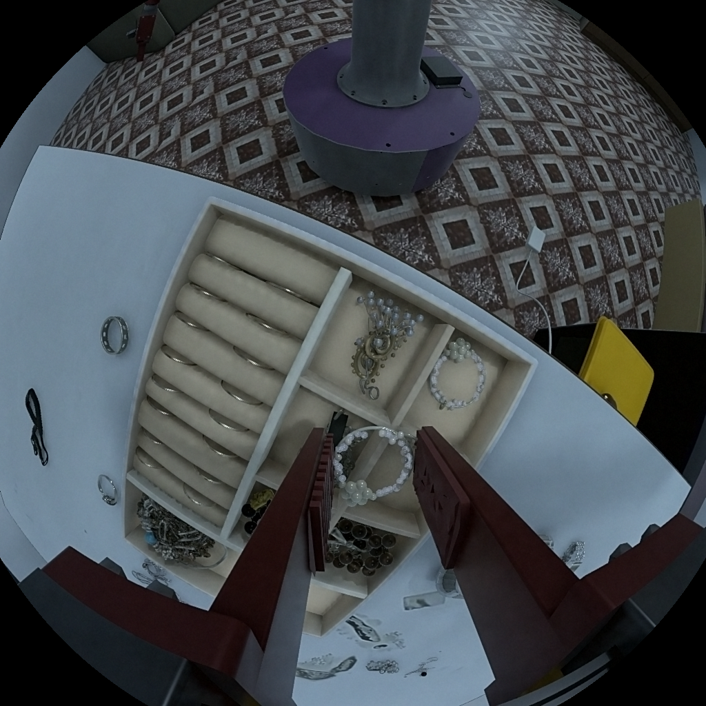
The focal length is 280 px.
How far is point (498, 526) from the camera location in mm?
37

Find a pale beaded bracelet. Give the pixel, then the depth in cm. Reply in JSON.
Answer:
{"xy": [361, 496], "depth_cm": 8.6}

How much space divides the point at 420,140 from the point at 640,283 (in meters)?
1.299

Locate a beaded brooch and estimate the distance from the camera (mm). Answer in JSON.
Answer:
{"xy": [380, 301], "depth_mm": 111}

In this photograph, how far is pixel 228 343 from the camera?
0.112 meters

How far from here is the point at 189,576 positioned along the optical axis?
11.9 centimetres

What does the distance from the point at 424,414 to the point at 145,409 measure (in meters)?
0.132

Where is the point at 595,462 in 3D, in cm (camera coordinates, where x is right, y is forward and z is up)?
(16.2, 12.9, -7.4)

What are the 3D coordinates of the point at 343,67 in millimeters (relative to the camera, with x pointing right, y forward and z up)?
(-28, 497, 798)

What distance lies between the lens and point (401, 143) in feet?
1.750

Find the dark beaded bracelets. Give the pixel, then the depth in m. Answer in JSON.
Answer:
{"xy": [341, 533], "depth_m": 0.118}

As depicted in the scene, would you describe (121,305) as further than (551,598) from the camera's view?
Yes

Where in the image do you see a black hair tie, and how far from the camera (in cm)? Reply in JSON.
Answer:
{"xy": [39, 409], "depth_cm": 13.0}

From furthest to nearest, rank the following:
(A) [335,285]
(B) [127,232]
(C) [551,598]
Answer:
(B) [127,232]
(A) [335,285]
(C) [551,598]

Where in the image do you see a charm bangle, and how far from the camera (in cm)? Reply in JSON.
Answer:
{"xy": [149, 538], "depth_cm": 11.7}

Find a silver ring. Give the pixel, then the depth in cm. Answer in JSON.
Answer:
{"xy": [103, 330], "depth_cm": 11.9}

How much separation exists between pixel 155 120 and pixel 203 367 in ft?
5.263

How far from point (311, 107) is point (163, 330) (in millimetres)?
748

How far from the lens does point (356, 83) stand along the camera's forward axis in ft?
1.574

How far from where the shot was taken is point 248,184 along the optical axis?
0.830 metres

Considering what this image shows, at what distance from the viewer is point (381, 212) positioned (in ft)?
2.750

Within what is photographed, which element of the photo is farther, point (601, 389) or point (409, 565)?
point (601, 389)

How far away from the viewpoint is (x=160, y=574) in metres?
0.143
